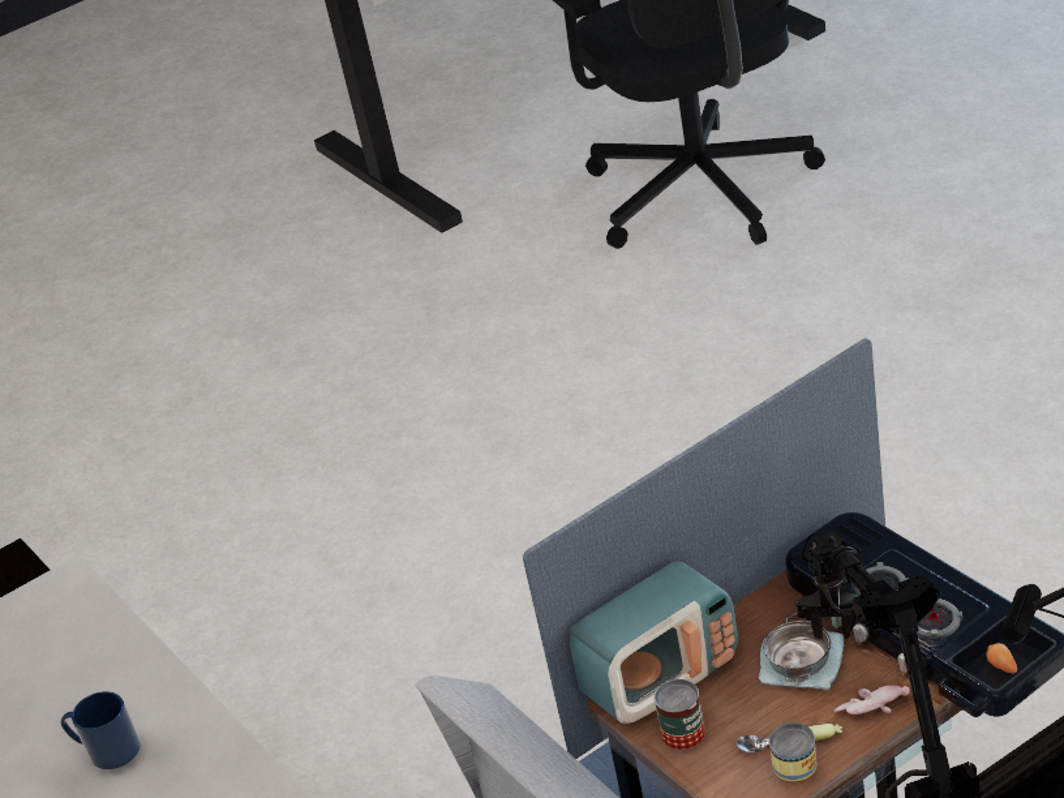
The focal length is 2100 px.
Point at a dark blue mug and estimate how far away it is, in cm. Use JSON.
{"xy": [89, 717], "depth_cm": 321.1}
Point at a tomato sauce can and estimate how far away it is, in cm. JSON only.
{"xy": [681, 703], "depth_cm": 303.0}
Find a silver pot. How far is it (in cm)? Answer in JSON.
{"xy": [789, 660], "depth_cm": 316.2}
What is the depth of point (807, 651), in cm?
317.1
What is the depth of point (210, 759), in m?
3.19
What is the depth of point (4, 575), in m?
3.70
